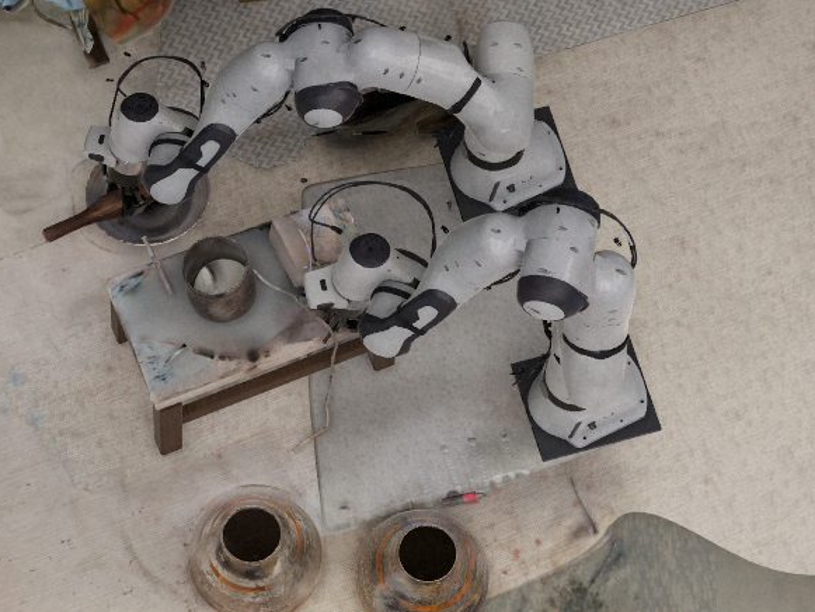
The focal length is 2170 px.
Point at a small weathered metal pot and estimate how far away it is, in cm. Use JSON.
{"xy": [265, 542], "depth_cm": 412.9}
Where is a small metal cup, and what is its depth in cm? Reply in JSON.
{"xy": [225, 298], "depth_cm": 388.4}
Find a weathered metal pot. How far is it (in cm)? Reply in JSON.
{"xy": [422, 570], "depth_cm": 415.1}
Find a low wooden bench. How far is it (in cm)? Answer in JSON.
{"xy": [171, 420], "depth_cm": 403.8}
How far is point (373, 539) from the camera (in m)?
4.091
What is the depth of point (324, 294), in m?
3.802
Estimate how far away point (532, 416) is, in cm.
405.4
